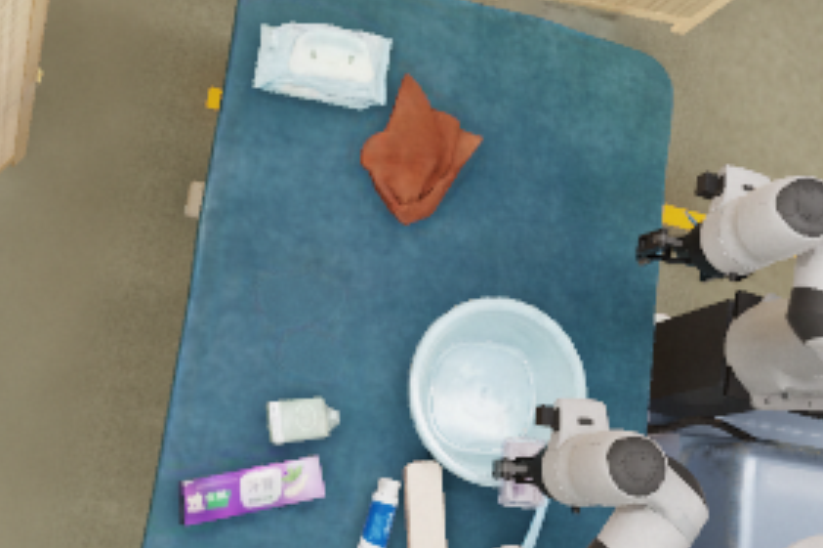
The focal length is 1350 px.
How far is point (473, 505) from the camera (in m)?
1.92
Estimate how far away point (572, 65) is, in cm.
214.1
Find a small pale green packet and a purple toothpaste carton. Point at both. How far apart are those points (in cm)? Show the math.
Small pale green packet: pixel (282, 429), depth ≈ 182.9 cm
Purple toothpaste carton: pixel (224, 499), depth ≈ 176.8 cm
Gap in the image plane ≈ 10.6 cm
Depth gap = 182.9 - 176.8 = 6.1 cm
Total distance = √(gap in the image plane² + depth gap²) = √(10.6² + 6.1²) = 12.2 cm
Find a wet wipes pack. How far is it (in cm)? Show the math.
Location: (335, 51)
Opposite edges: (261, 50), (386, 75)
Size in pixels = √((386 - 261)² + (75 - 50)²) = 127 px
True size ≈ 18.5 cm
Distance from the camera = focal length · true size / size in pixels = 1350 · 18.5 / 127 = 196.7 cm
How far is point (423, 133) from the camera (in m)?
2.00
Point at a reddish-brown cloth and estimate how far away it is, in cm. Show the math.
Location: (393, 162)
Opposite edges: (380, 132), (453, 180)
Size in pixels = √((453 - 380)² + (180 - 132)²) = 87 px
True size ≈ 13.0 cm
Distance from the camera = focal length · true size / size in pixels = 1350 · 13.0 / 87 = 201.7 cm
